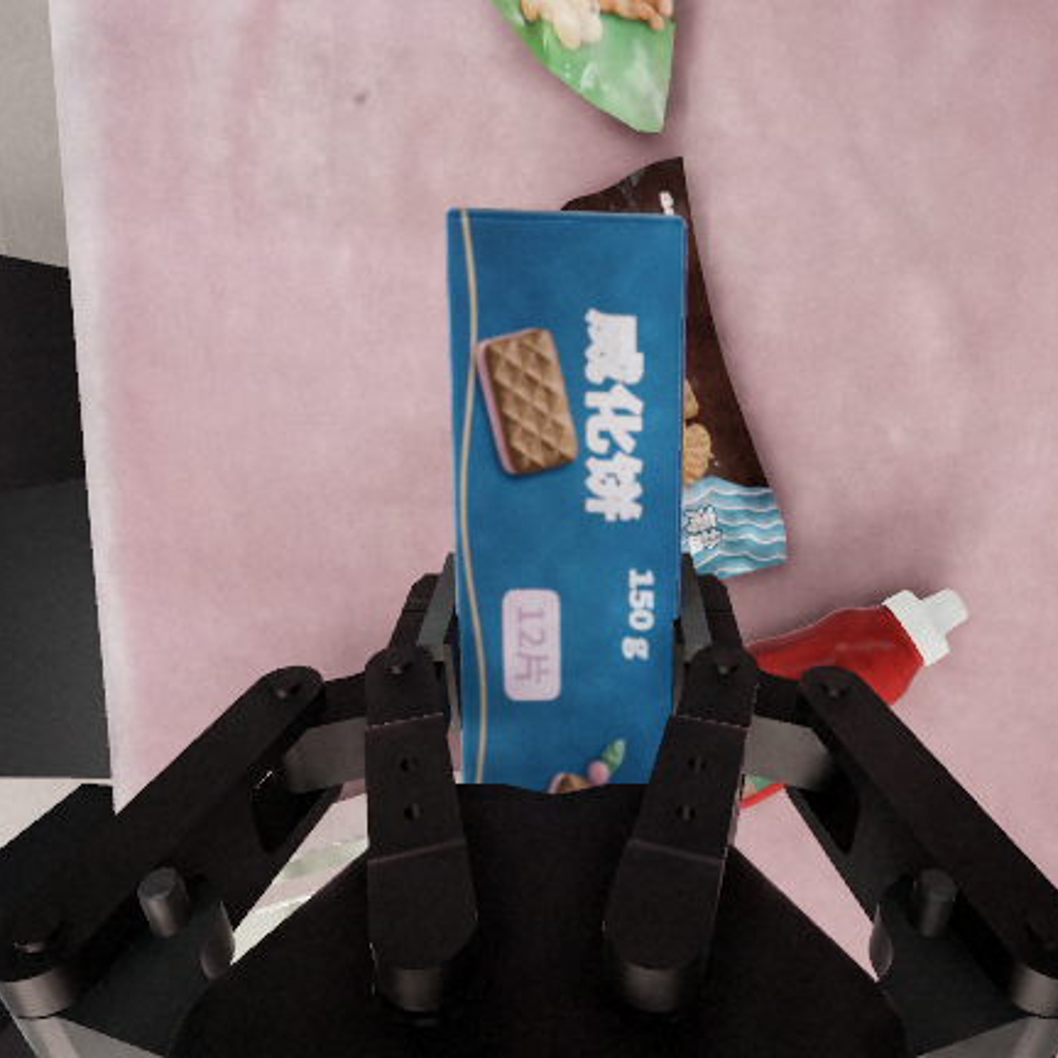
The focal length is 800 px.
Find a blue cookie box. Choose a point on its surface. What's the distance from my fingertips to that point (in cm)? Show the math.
Where the fingertips would meet: at (570, 598), depth ≈ 18.2 cm
Blue cookie box: at (552, 390), depth ≈ 14.8 cm
Forward = object depth − fingertip depth = 14.8 − 18.2 = -3.4 cm
Right of the fingertips ≈ -0.2 cm
Down from the fingertips ≈ -4.1 cm
Distance = √(forward² + right² + down²) = √((-3.4)² + (-0.2)² + (-4.1)²) = 5.3 cm
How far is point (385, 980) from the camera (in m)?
0.088
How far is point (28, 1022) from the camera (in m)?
0.095
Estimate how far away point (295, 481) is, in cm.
43.9
